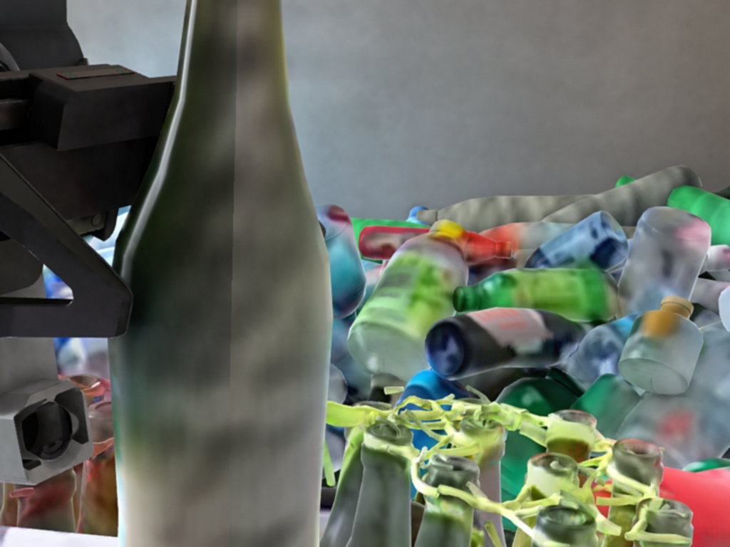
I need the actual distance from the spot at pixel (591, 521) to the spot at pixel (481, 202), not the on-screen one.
91.9 centimetres
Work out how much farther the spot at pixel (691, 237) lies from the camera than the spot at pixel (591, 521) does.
63.6 centimetres
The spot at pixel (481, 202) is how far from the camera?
144.2 centimetres
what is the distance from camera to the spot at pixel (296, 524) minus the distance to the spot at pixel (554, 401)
-76.7 centimetres
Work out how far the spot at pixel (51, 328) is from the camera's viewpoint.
31.9 centimetres
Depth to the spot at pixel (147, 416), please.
32.9 centimetres
